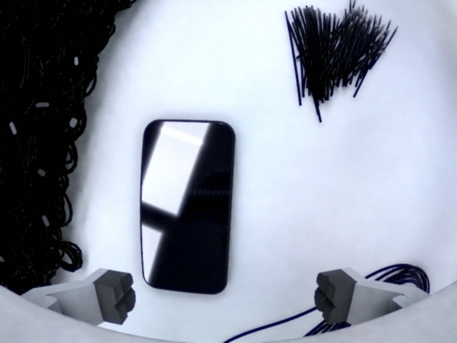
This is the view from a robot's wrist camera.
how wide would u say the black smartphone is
roughly 7.1 centimetres
